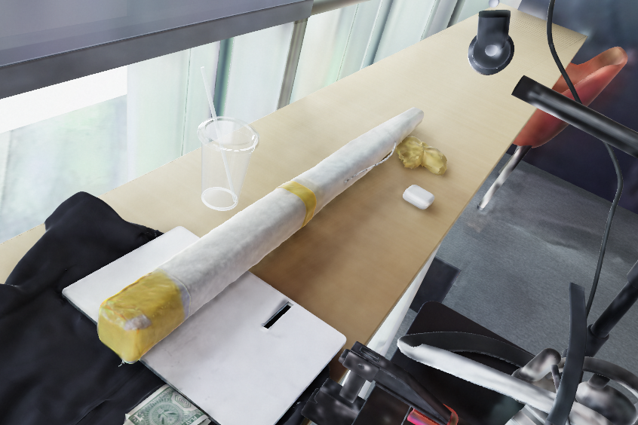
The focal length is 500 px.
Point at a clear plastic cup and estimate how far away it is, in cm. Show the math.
Position in the image: (222, 188)
Edge pixels: (201, 175), (243, 182)
Span in pixels = sqrt((243 - 201)^2 + (182 - 175)^2) = 43 px
Actual span ≈ 6.6 cm
Distance = focal length * actual span / span in pixels = 500 * 6.6 / 43 = 76.7 cm
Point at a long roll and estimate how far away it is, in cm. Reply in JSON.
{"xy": [151, 316], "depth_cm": 53.3}
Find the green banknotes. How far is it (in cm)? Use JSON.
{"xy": [154, 419], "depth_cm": 50.2}
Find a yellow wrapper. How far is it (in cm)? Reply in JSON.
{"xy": [412, 154], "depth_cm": 106.7}
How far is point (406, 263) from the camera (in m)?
0.823
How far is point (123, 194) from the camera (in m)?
0.801
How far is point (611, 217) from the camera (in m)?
0.466
